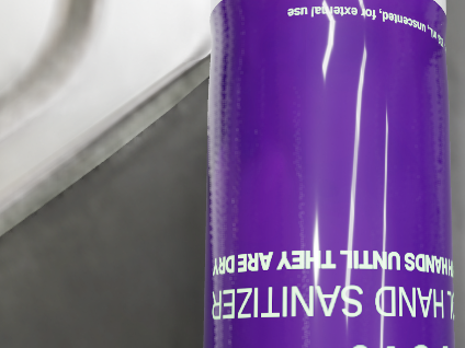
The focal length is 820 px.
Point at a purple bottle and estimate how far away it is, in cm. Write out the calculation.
Position in the image: (373, 107)
Opposite edges: (205, 236), (451, 236)
Span in pixels = 451 - 205 = 246 px
True span: about 4.5 cm
Depth = focal length * true span / span in pixels = 820 * 4.5 / 246 = 15.0 cm
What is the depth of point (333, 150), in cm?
13.8
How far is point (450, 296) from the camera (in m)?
0.150
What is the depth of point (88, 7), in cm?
19.5
